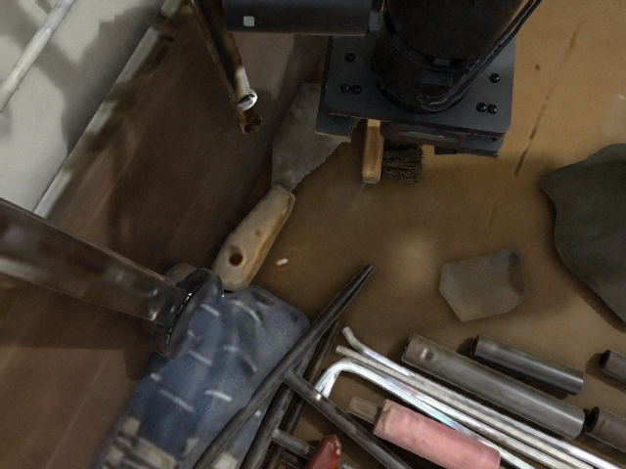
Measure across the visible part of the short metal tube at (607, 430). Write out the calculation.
Real size ~ 1.9 cm
Opposite edges: (602, 441), (616, 414)
Size in the image = sqrt((616 - 602)**2 + (441 - 414)**2) = 30 px
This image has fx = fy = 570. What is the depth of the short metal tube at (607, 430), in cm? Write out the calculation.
Distance from the camera = focal length * real size / size in the image = 570 * 1.9 / 30 = 36.1 cm
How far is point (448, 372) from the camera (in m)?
0.373
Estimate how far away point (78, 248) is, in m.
0.211
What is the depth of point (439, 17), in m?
0.228
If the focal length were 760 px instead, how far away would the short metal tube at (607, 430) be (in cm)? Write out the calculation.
Distance from the camera = focal length * real size / size in the image = 760 * 1.9 / 30 = 48.1 cm
